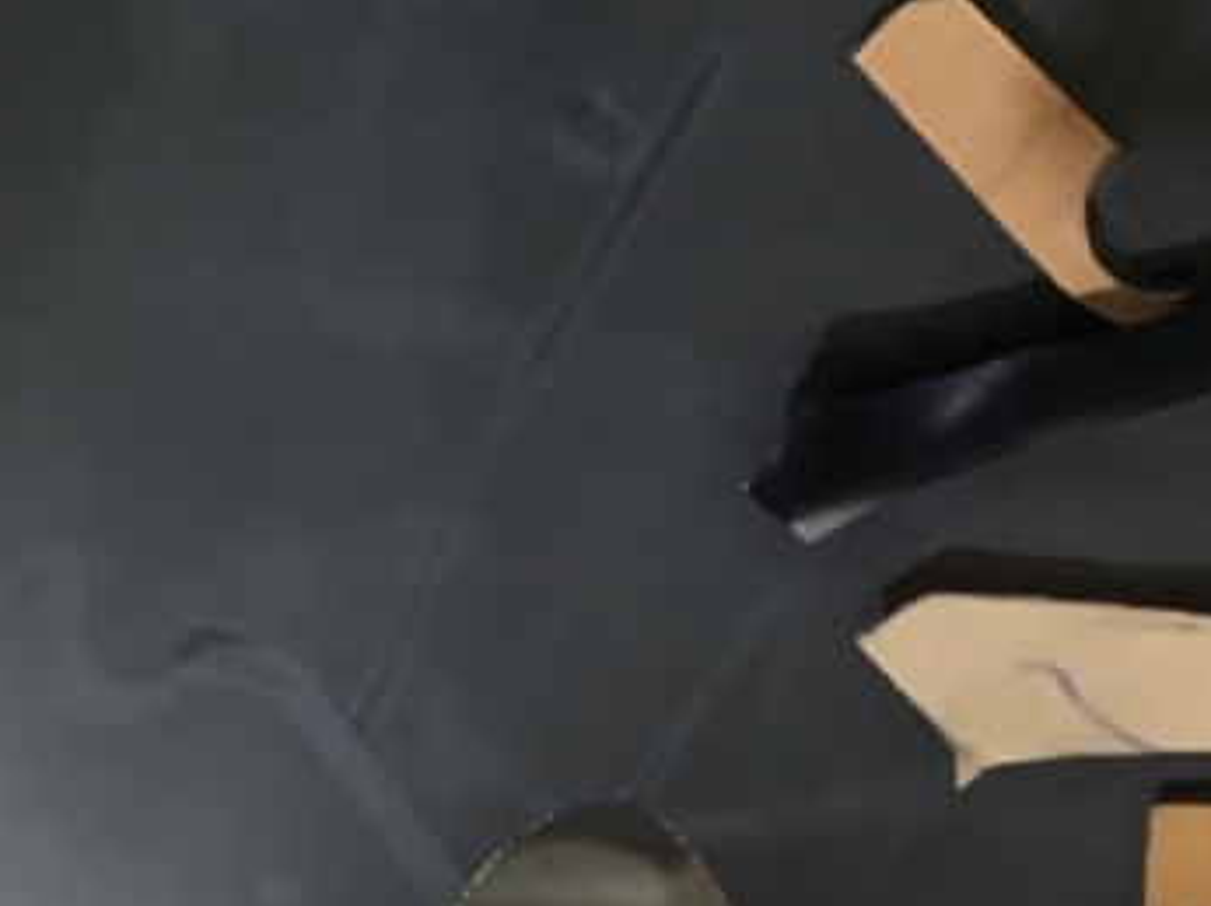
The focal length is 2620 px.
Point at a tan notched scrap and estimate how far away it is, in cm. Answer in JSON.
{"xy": [1044, 134], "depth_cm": 21.0}
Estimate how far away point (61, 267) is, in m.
0.216
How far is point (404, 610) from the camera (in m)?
0.225
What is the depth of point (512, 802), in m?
0.230
